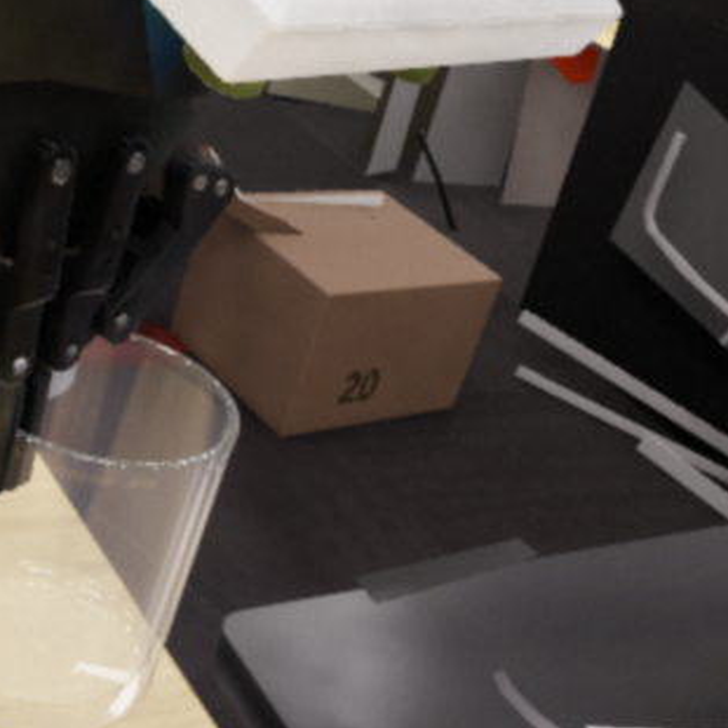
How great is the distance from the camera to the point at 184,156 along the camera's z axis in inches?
15.99

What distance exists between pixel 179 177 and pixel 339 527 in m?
1.721

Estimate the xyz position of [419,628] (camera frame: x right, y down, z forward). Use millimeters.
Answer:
(27, 132, 754)

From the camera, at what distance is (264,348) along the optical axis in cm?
227.5

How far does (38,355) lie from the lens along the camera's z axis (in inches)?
15.59

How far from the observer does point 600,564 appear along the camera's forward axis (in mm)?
857

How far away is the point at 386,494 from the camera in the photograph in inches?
87.44

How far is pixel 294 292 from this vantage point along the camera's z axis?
2.211 metres

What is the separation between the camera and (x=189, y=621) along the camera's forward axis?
1.809 metres

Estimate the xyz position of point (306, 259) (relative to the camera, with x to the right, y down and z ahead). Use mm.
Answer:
(-87, -157, 2242)

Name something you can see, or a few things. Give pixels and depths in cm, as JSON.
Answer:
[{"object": "cardboard box", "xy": [297, 327], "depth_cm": 221.4}]

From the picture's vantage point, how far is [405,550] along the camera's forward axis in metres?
2.103
